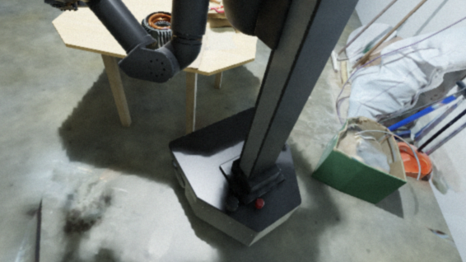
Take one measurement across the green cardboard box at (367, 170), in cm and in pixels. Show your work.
Physical span ≈ 46.0 cm
Endpoints: (354, 196), (389, 130)
Span in the image = √((389 - 354)² + (196 - 130)²) = 75 px
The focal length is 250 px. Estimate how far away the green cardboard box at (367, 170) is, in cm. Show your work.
Distance from the camera = focal length × physical span / span in the image = 250 × 46.0 / 75 = 153.3 cm
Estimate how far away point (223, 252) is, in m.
1.269
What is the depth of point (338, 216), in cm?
146.7
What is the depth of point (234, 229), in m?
1.198
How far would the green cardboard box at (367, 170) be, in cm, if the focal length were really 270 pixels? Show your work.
Distance from the camera = focal length × physical span / span in the image = 270 × 46.0 / 75 = 165.6 cm
